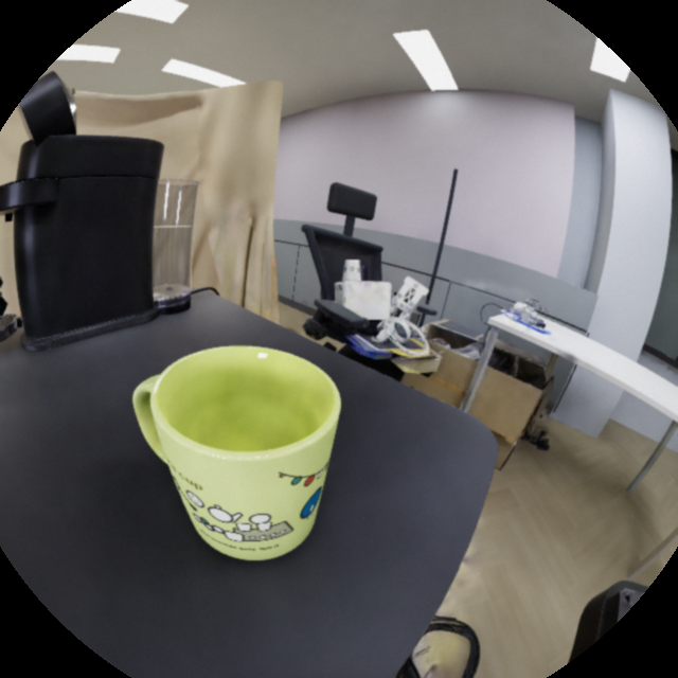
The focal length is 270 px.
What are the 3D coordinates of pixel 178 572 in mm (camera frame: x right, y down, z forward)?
(-87, 126, 91)

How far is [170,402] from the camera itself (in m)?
0.108

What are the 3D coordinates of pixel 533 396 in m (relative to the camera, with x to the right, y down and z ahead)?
(0.848, 0.252, 0.968)

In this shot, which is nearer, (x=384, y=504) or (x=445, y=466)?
(x=384, y=504)

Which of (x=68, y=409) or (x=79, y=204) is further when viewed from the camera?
(x=79, y=204)

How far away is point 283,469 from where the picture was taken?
0.086m

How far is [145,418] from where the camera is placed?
0.444 feet

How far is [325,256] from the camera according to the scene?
44.62 inches

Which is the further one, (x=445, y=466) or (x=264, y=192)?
(x=264, y=192)

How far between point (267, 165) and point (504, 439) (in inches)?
55.53

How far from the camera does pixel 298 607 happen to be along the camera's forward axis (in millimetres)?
91

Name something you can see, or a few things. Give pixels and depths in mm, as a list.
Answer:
- black coffee machine (63,238): 215 mm
- yellow green mug (262,465): 81 mm

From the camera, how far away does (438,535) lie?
142 mm

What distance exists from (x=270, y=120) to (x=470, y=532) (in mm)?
899

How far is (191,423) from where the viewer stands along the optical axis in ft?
0.440

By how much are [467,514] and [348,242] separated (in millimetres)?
1125

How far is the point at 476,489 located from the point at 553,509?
1.322m

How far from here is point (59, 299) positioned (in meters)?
0.237
